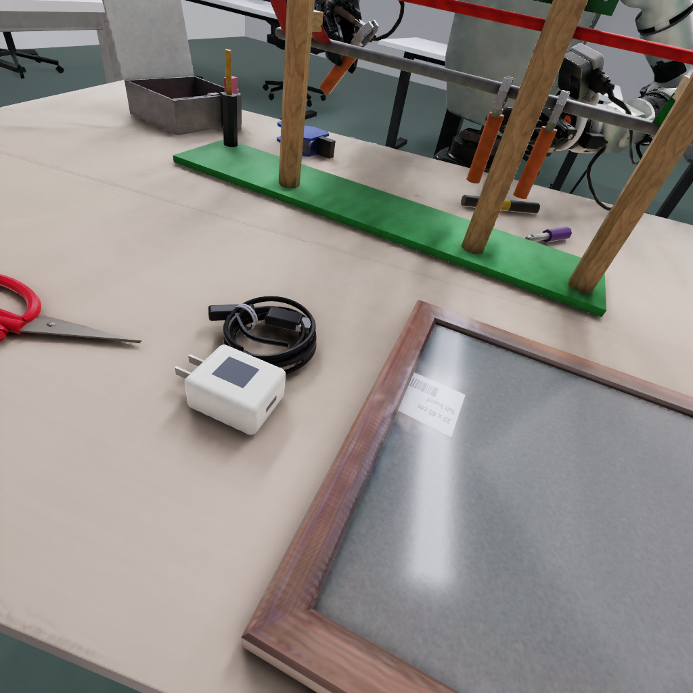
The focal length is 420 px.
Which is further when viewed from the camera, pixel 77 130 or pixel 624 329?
pixel 77 130

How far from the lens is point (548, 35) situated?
32.7 cm

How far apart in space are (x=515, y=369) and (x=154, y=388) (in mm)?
253

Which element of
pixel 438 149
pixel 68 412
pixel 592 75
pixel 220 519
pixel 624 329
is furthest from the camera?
pixel 438 149

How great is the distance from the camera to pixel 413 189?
0.595m

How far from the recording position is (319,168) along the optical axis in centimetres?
59.6

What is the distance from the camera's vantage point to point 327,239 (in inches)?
17.48

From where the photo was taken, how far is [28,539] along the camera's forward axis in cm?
19.0

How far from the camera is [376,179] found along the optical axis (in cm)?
60.0

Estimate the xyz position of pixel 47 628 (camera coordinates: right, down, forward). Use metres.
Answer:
(-0.120, 0.113, 0.168)

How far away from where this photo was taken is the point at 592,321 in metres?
0.404

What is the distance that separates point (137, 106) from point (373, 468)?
2.181 feet

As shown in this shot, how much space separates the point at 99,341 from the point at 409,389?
0.214 meters

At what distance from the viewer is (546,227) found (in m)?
0.565

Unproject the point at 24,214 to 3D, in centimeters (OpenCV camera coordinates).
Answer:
(-30.0, -12.3, 38.9)

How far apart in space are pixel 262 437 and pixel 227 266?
0.190 m

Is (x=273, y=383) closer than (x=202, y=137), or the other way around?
(x=273, y=383)
